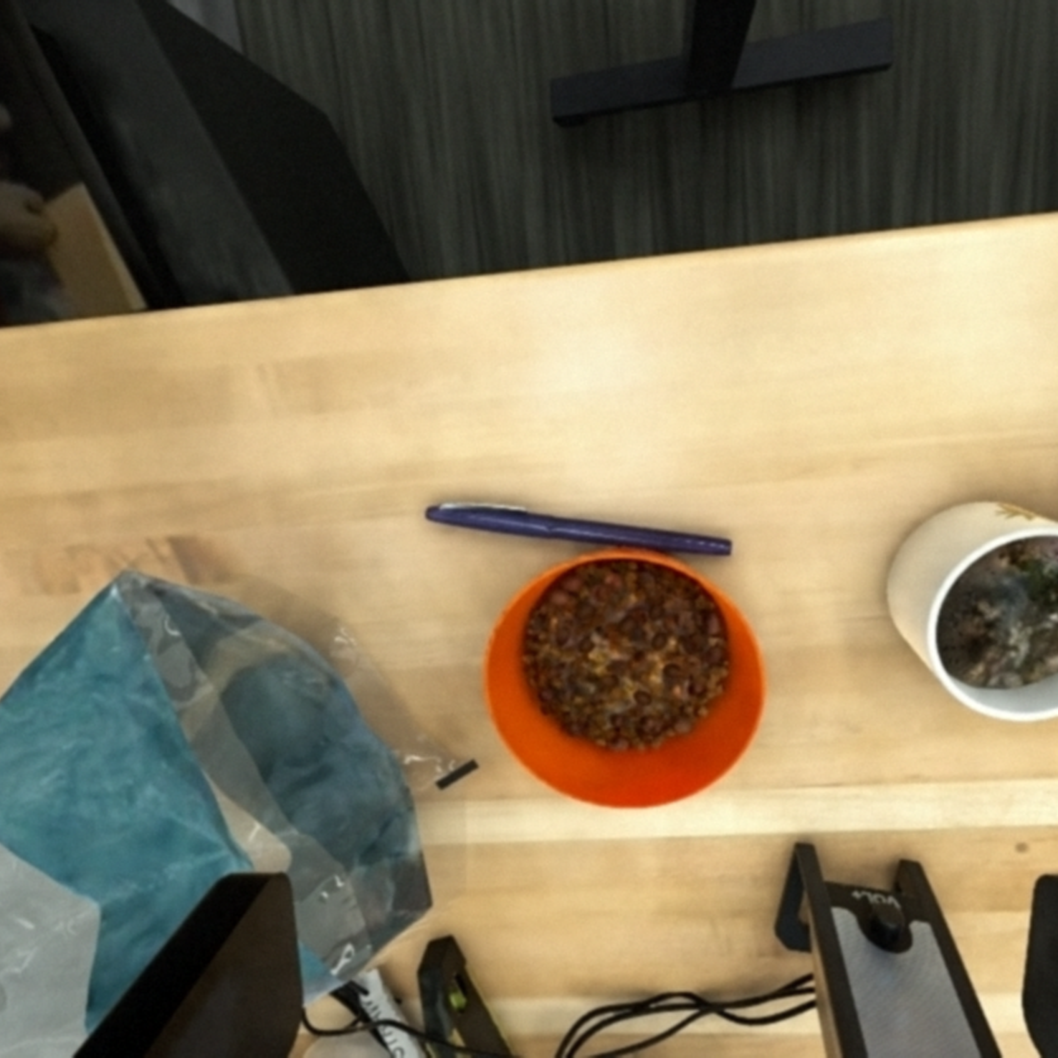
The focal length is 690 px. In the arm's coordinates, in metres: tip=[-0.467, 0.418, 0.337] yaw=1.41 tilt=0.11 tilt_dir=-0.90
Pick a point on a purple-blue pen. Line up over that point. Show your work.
Purple-blue pen: pixel (614, 536)
Spot straight below the gripper: (655, 501)
Error right in the image ≈ -0.018 m
Error up in the image ≈ -0.014 m
Image right, in the arm's axes = (cos(yaw), sin(yaw)) = (cos(1.41), sin(1.41)) = (0.160, 0.987)
Image up, in the arm's axes = (-sin(yaw), cos(yaw)) = (-0.987, 0.160)
Move = error right · image right + error up · image up = -0.018 · (0.160, 0.987) + (-0.014) · (-0.987, 0.160) = (0.011, -0.020) m
Target = tip + move = (-0.467, 0.418) + (0.011, -0.020) = (-0.456, 0.398) m
Distance to move = √(0.011² + (-0.020)²) = 0.023 m
Already lined up (within 0.02 m)? 0.023 ≥ 0.02, so no
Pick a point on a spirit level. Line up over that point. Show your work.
Spirit level: pixel (455, 991)
Spot straight below the gripper: (655, 501)
Error right in the image ≈ -0.104 m
Error up in the image ≈ -0.270 m
Image right, in the arm's axes = (cos(yaw), sin(yaw)) = (cos(1.41), sin(1.41)) = (0.160, 0.987)
Image up, in the arm's axes = (-sin(yaw), cos(yaw)) = (-0.987, 0.160)
Move = error right · image right + error up · image up = -0.104 · (0.160, 0.987) + (-0.270) · (-0.987, 0.160) = (0.250, -0.146) m
Target = tip + move = (-0.467, 0.418) + (0.250, -0.146) = (-0.217, 0.272) m
Distance to move = √(0.250² + (-0.146)²) = 0.290 m
Already lined up (within 0.02 m)? 0.290 ≥ 0.02, so no
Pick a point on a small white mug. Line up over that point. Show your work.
Small white mug: pixel (967, 529)
Spot straight below the gripper: (655, 501)
Error right in the image ≈ 0.127 m
Error up in the image ≈ -0.002 m
Image right, in the arm's axes = (cos(yaw), sin(yaw)) = (cos(1.41), sin(1.41)) = (0.160, 0.987)
Image up, in the arm's axes = (-sin(yaw), cos(yaw)) = (-0.987, 0.160)
Move = error right · image right + error up · image up = 0.127 · (0.160, 0.987) + (-0.002) · (-0.987, 0.160) = (0.022, 0.125) m
Target = tip + move = (-0.467, 0.418) + (0.022, 0.125) = (-0.445, 0.543) m
Distance to move = √(0.022² + 0.125²) = 0.127 m
Already lined up (within 0.02 m)? 0.127 ≥ 0.02, so no
